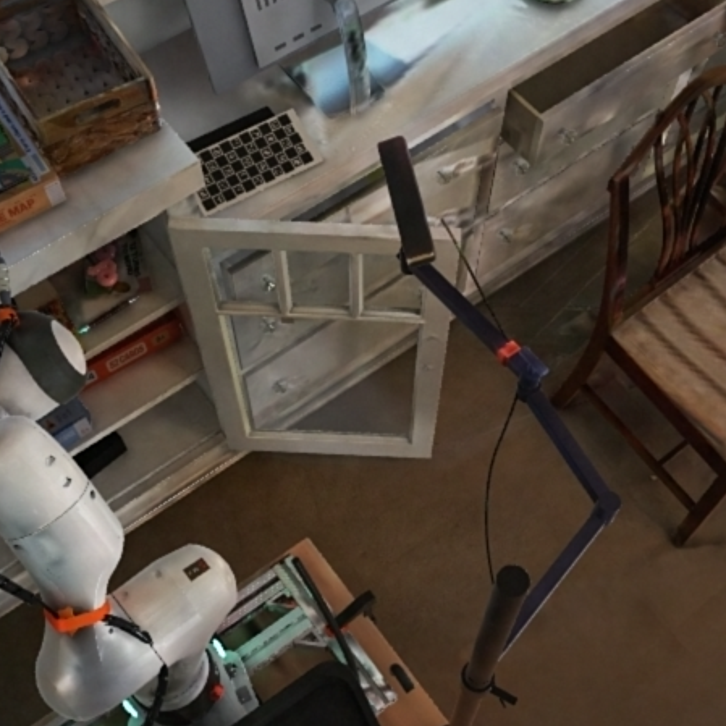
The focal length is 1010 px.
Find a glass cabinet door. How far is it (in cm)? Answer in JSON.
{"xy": [282, 367], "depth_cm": 214.8}
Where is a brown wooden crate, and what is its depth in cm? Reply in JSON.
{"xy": [63, 49], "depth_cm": 172.8}
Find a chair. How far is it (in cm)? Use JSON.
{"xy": [699, 312], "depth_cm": 226.1}
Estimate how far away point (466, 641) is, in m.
2.395
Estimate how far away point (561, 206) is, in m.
2.751
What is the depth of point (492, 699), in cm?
233.5
